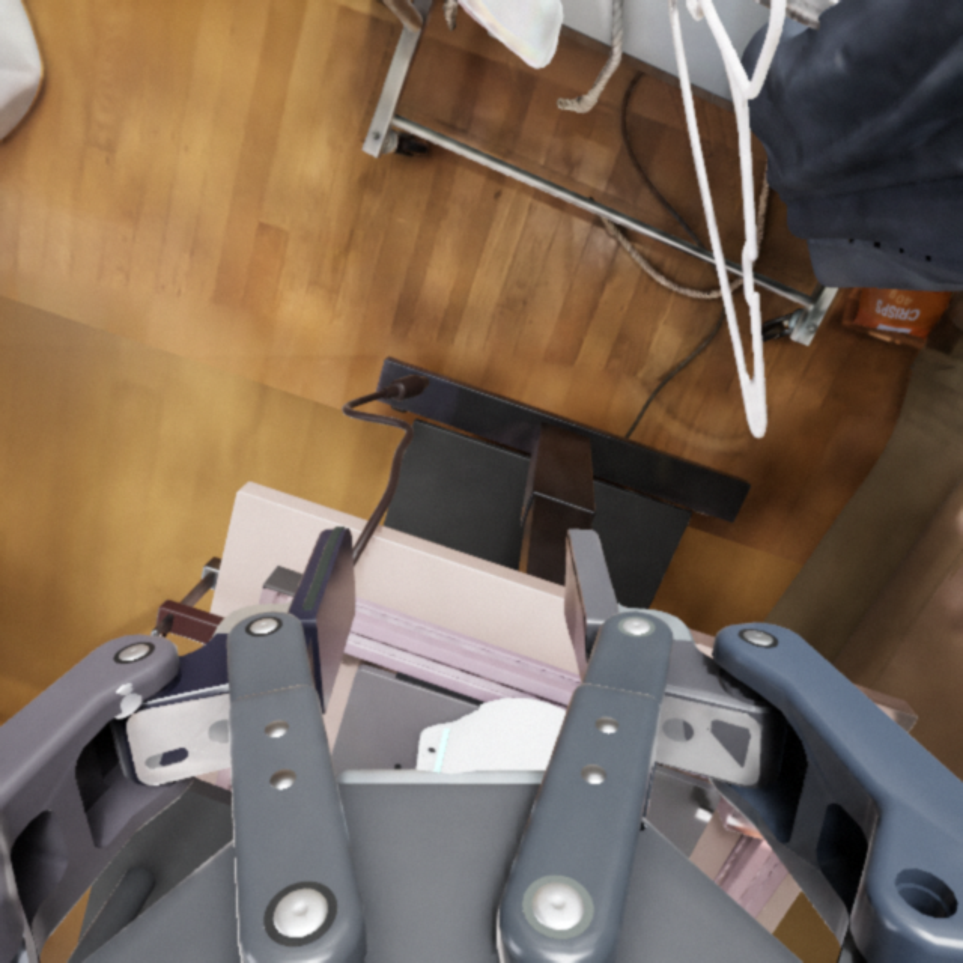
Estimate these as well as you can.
remaining gripper advance to the white hanger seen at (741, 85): 36.5 centimeters
end effector centering move for the white hanger: 16.1 centimeters right and 12.3 centimeters up
fingers to pixel (808, 6) forward along the gripper's axis: 29.2 centimeters
finger-to-pixel (774, 69) gap: 44.9 centimeters
fingertip aim correction toward pixel (920, 39): 18.6 centimeters right and 12.8 centimeters up
finger alignment to pixel (808, 6): 16.8 centimeters right and 15.2 centimeters up
